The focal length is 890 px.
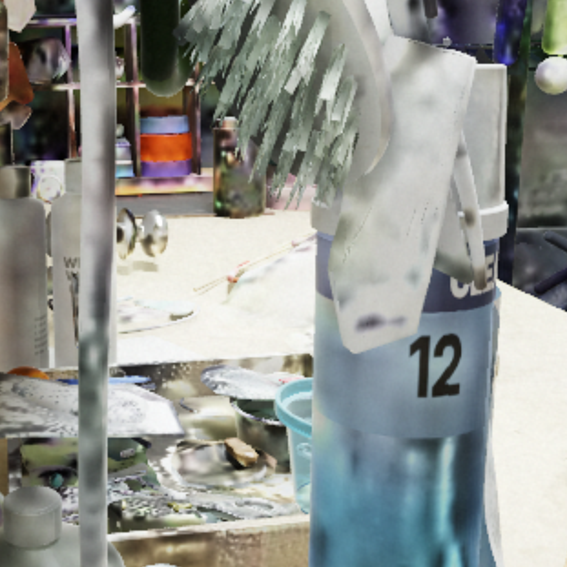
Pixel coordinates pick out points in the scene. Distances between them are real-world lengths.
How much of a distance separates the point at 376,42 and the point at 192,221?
3.979 feet

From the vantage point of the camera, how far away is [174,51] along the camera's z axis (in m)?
0.193

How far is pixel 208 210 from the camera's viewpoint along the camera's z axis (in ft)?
4.847

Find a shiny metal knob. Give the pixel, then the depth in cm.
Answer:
(157, 239), 107.3 cm

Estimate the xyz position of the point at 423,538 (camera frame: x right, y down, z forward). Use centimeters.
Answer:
(5.0, 9.3, 34.2)

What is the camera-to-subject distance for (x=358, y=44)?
0.200 m

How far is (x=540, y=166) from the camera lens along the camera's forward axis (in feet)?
6.649

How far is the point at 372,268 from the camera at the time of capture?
0.243 meters

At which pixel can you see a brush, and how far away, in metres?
(274, 41), 0.196 metres

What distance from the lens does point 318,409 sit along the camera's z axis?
1.158 ft

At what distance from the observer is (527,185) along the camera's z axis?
6.655ft

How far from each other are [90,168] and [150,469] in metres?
0.388

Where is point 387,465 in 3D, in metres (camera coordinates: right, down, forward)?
(0.036, 0.065, 0.335)

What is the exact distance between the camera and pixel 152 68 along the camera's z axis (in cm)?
19.6
